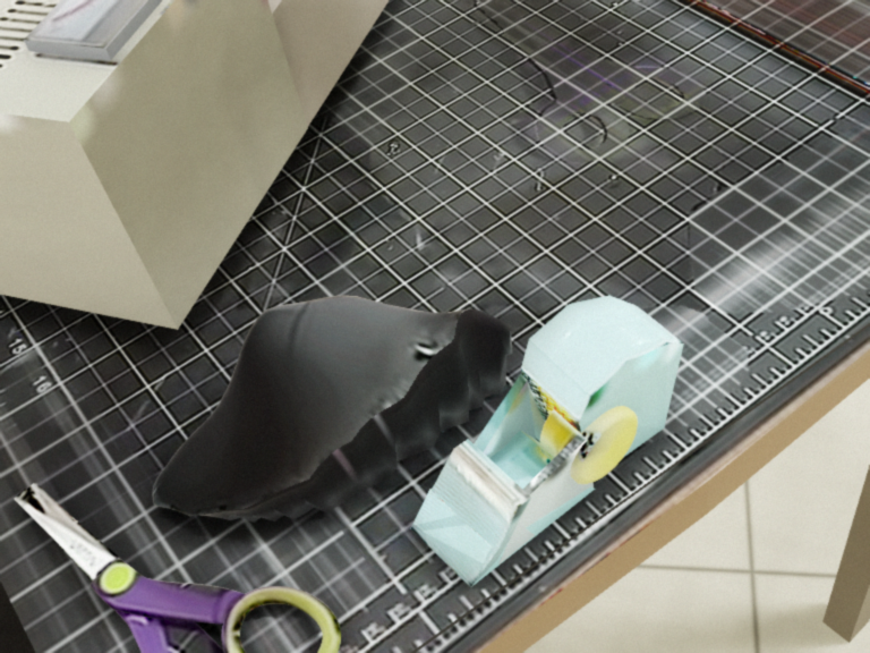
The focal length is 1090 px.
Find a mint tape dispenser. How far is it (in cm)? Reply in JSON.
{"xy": [581, 414], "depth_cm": 31.1}
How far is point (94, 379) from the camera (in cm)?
40.9
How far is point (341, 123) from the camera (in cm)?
48.9
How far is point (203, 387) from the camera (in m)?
0.399
